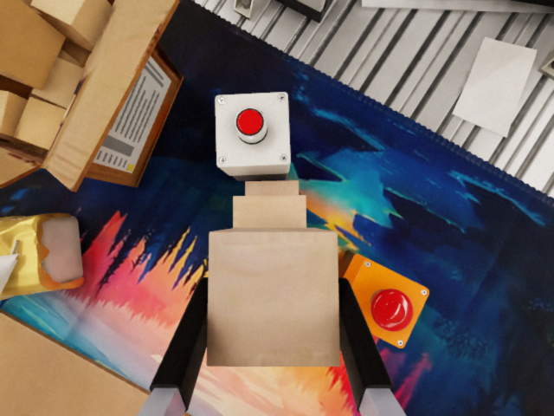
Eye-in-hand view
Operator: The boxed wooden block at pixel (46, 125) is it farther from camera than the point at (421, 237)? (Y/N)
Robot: N
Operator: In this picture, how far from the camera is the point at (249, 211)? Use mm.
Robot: Roughly 163 mm
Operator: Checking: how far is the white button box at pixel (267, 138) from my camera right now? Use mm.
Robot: Roughly 200 mm
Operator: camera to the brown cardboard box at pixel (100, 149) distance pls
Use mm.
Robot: Roughly 214 mm
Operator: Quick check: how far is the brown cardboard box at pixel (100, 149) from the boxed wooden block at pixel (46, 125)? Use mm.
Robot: Roughly 41 mm
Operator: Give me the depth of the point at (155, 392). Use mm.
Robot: Roughly 65 mm
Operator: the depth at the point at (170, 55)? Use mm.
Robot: Roughly 293 mm
